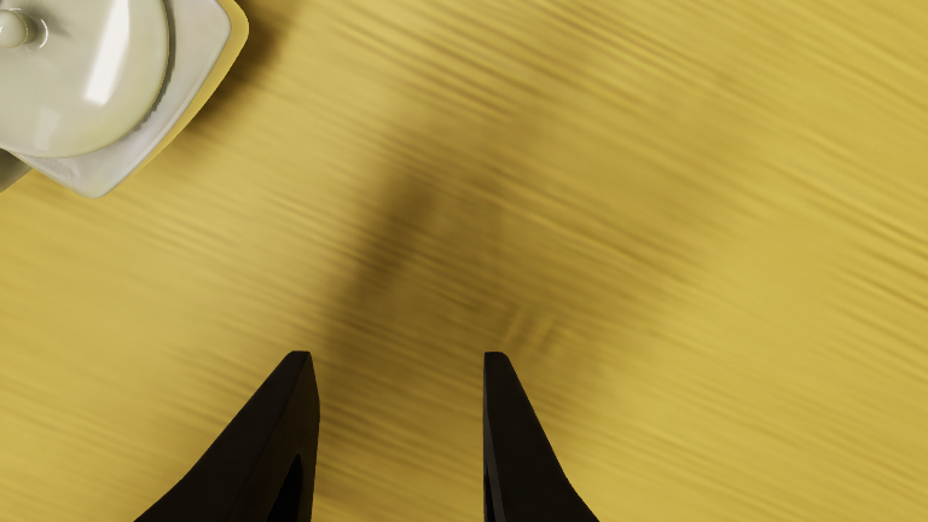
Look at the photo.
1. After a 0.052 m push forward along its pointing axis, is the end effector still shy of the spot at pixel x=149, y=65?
yes
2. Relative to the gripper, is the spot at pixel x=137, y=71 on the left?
yes
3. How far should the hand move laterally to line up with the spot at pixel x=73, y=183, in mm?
84 mm left
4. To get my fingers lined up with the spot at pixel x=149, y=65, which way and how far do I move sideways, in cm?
5.9 cm left
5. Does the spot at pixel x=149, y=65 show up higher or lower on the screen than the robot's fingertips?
higher
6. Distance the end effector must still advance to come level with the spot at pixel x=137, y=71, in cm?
7.8 cm
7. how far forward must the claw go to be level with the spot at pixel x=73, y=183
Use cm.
7.5 cm
